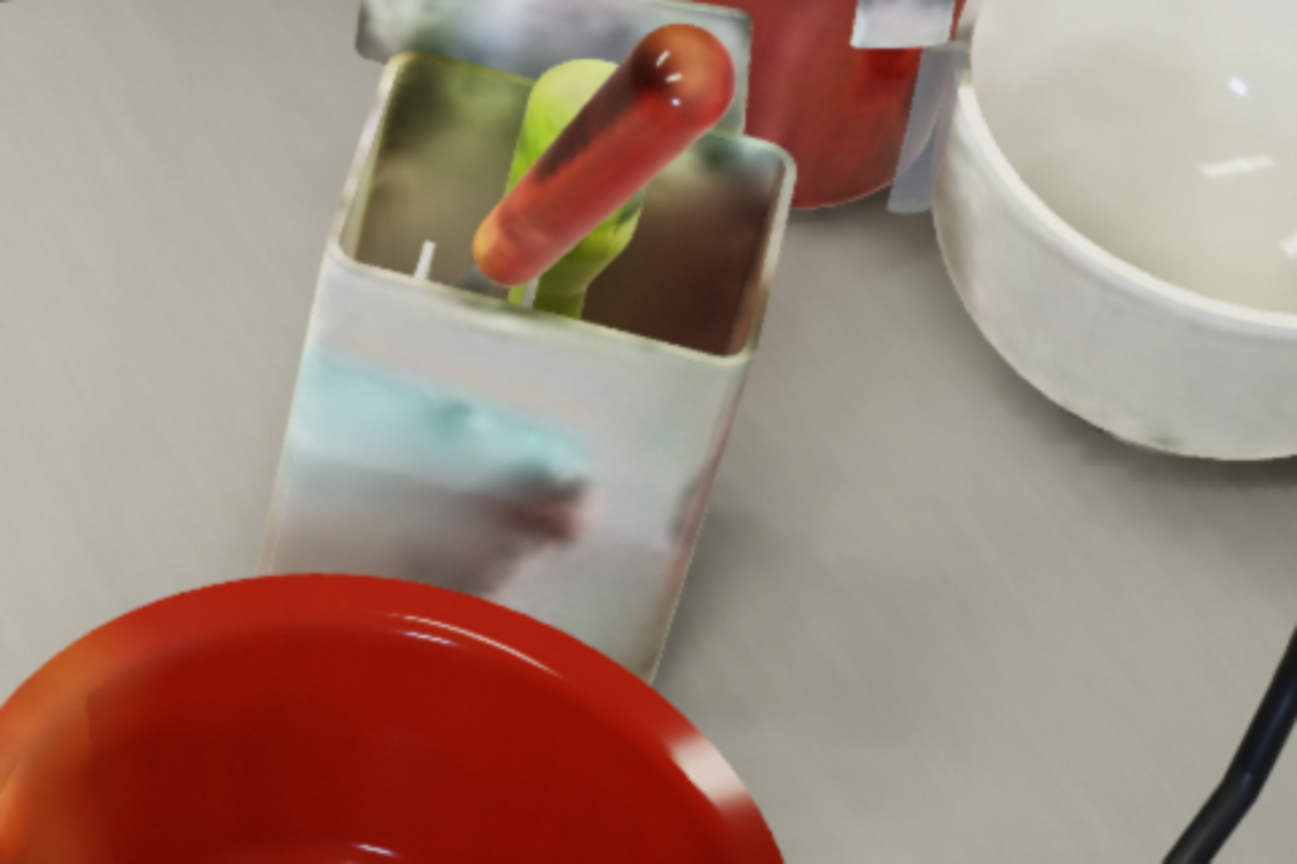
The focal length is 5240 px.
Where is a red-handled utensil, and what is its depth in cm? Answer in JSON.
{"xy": [550, 203], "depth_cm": 93.4}
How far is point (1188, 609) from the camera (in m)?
1.084
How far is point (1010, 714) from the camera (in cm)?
105.6
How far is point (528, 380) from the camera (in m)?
0.984
